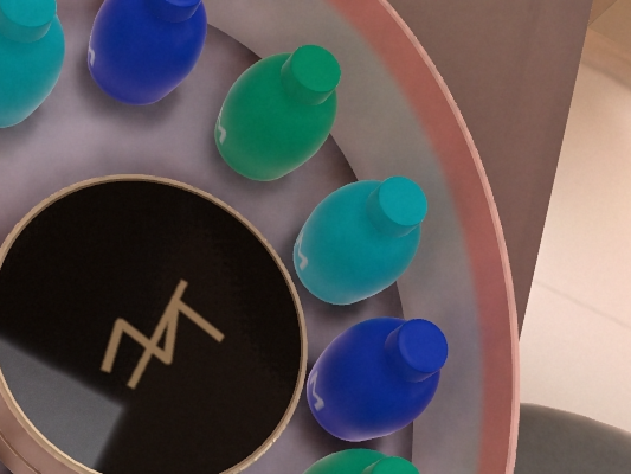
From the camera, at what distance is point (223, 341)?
0.32 m

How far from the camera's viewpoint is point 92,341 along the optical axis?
0.31 meters

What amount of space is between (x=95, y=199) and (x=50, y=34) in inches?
1.54

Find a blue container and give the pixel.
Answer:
(355, 372)

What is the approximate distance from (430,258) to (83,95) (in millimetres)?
96

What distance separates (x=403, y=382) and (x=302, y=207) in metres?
0.07

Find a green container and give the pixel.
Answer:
(266,95)

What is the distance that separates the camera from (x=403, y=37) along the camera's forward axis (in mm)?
349

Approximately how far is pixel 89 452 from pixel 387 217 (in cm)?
8.8

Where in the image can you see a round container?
[90,316]

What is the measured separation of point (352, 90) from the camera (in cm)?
37.3

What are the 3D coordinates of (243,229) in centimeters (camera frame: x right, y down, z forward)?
(-1.7, -0.2, 33.4)

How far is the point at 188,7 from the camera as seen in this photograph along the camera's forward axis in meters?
0.34

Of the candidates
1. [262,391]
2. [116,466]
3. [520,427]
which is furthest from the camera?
[520,427]

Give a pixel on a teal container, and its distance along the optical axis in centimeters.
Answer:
(349, 221), 34.2 centimeters

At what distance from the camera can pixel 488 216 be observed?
33.8 centimetres

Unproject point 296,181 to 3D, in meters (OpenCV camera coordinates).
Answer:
(-0.005, -0.014, 0.378)

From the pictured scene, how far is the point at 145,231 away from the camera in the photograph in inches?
12.74

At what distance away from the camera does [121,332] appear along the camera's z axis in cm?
31.2

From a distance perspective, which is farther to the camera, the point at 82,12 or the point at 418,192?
the point at 82,12

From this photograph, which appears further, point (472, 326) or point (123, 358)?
point (472, 326)
